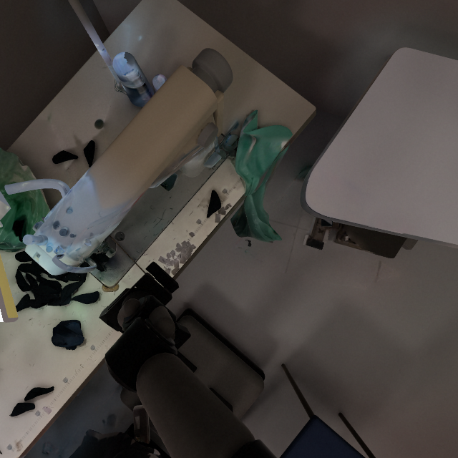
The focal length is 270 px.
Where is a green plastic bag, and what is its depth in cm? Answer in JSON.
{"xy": [252, 157], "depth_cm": 64.3}
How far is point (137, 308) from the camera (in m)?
0.350
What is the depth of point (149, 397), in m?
0.248
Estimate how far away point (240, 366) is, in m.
1.156
